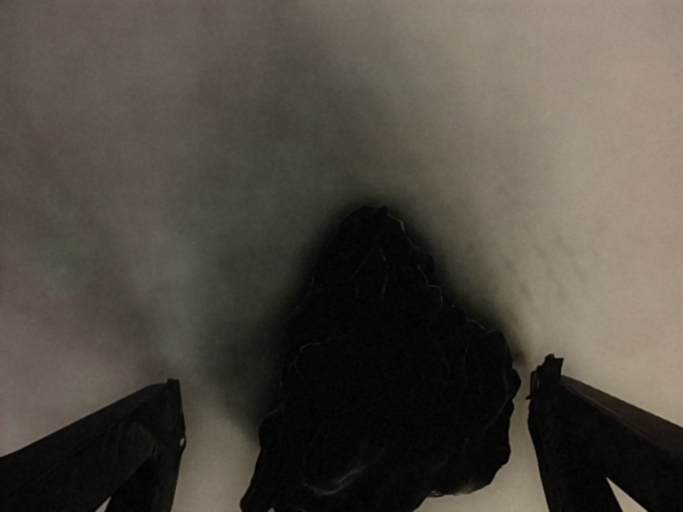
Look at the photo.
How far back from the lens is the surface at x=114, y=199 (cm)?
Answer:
9.6 centimetres
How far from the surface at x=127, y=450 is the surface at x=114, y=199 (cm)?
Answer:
5.1 centimetres
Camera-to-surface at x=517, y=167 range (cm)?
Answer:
9.4 centimetres
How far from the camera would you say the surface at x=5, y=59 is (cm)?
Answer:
9.1 centimetres
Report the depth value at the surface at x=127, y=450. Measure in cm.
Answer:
7.1 centimetres
